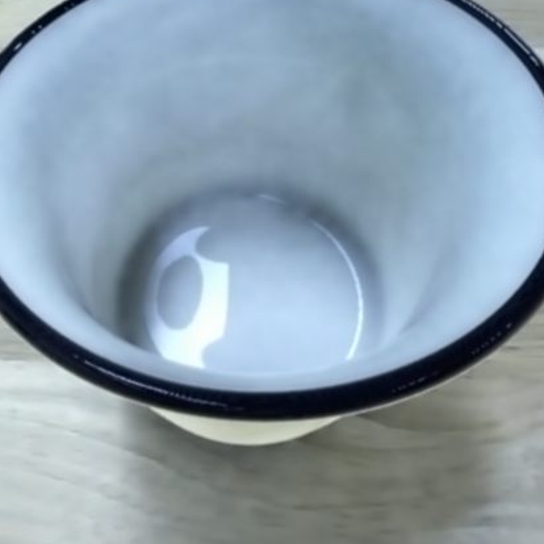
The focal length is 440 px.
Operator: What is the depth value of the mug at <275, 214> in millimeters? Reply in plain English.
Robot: The camera is separated from the mug at <275, 214> by 150 millimeters.
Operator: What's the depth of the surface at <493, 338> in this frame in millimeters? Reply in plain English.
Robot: The camera is separated from the surface at <493, 338> by 53 millimeters.
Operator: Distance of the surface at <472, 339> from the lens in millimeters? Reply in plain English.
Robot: The image puts the surface at <472, 339> at a depth of 53 millimeters.
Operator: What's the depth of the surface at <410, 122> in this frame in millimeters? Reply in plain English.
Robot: Looking through the camera, the surface at <410, 122> is about 99 millimeters away.
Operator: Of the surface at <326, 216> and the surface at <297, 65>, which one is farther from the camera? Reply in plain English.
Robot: Given the surface at <297, 65> and the surface at <326, 216>, the farther one from the lens is the surface at <326, 216>.
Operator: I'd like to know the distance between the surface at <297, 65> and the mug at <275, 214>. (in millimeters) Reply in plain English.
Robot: The surface at <297, 65> and the mug at <275, 214> sit about 54 millimeters from each other.
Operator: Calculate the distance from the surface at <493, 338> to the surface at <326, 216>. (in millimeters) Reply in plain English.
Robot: distance from the surface at <493, 338> to the surface at <326, 216> is roughly 99 millimeters
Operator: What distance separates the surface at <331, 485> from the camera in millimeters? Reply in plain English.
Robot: Seen from the camera, the surface at <331, 485> lies at a depth of 125 millimeters.
